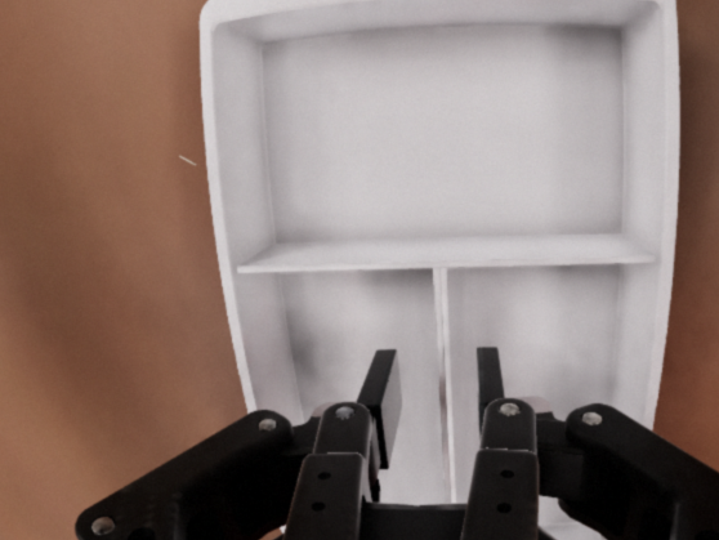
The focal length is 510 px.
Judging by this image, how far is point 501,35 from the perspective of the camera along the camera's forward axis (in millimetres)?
154

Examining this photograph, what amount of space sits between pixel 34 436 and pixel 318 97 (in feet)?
0.880

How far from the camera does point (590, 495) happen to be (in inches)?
3.98

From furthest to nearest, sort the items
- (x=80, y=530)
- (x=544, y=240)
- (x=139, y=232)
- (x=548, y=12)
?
(x=139, y=232) → (x=544, y=240) → (x=548, y=12) → (x=80, y=530)

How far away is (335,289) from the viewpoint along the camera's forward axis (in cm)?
19.1

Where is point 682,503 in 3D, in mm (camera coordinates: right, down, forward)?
(55, 42, 69)

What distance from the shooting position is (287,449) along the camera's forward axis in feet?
0.377

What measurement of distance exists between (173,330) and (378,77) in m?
0.137

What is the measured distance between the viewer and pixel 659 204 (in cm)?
13.0

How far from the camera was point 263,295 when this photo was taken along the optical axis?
183 mm

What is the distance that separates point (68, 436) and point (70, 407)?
2.3cm

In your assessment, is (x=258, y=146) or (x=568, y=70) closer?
(x=568, y=70)

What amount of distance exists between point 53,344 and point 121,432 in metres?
0.058

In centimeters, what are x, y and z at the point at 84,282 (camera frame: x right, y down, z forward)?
(-13.3, 0.6, 22.0)

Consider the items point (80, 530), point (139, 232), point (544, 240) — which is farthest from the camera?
point (139, 232)

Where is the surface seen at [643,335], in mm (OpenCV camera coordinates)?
(92, 22, 146)

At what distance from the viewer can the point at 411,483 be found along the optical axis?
8.30 inches

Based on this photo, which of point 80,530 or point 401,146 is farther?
point 401,146

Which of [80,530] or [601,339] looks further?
[601,339]

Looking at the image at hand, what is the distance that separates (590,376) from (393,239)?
94 mm

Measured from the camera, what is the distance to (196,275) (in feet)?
0.673

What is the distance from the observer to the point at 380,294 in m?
0.188

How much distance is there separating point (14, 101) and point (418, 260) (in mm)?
214
